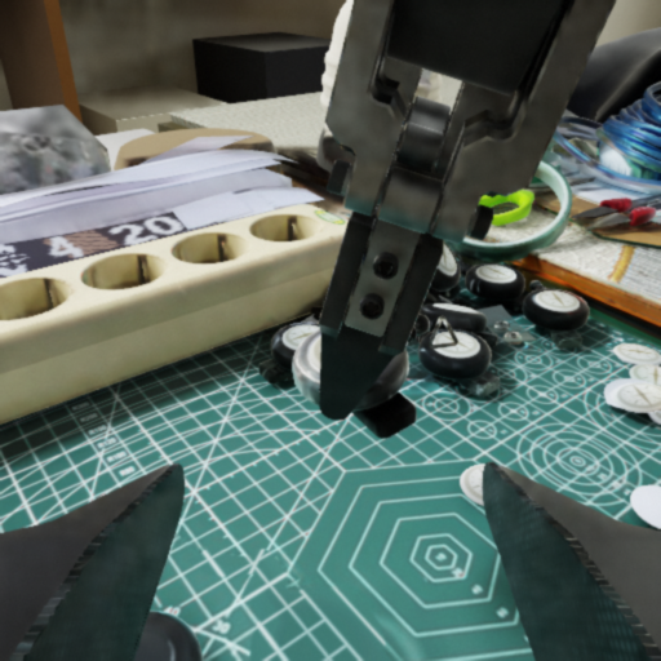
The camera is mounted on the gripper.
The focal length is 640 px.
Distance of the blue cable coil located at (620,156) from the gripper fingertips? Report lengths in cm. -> Approximately 43.1 cm
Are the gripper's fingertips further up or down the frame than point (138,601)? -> Up
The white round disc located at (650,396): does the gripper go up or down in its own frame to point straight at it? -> Down
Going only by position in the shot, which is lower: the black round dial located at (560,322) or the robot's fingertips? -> The robot's fingertips
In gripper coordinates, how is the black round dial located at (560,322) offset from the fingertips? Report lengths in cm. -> Right: 11.3 cm, down: 1.9 cm and forward: 21.6 cm
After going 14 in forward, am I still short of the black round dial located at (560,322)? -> No
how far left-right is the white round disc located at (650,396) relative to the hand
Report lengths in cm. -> Right: 13.4 cm
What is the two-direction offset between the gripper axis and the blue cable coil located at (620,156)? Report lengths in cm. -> Right: 20.4 cm and up: 6.8 cm
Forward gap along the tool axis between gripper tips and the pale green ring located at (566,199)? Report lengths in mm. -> Approximately 292 mm
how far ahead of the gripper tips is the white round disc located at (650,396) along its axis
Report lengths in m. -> Approximately 0.165 m
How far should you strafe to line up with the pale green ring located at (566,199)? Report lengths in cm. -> Right: 13.9 cm
